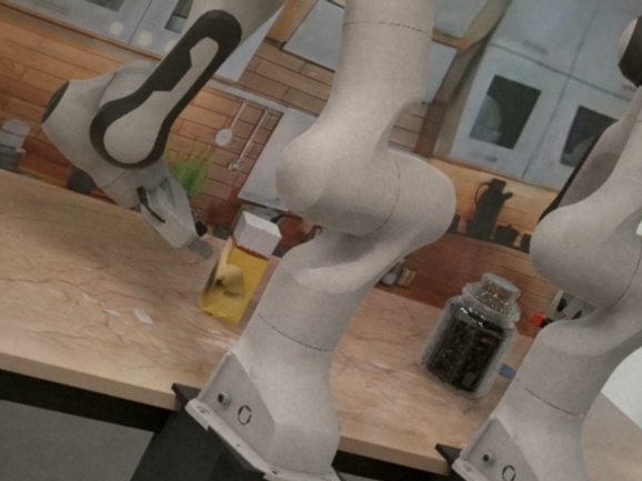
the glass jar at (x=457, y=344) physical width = 0.12 metres
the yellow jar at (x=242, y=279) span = 0.11 metres
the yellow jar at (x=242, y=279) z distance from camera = 2.99 metres
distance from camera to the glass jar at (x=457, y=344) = 3.20 metres
